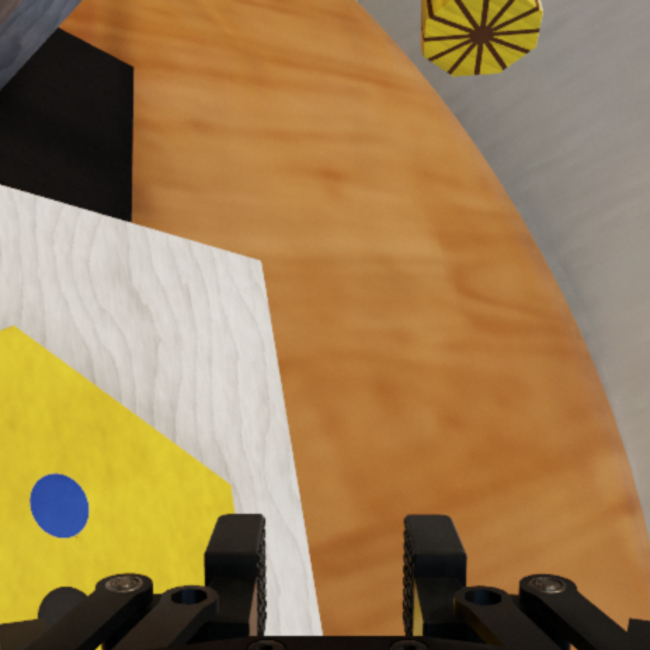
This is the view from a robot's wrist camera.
1. how far to point (244, 45) from the fingertips
a) 21.9 centimeters b) 37.6 centimeters
b)
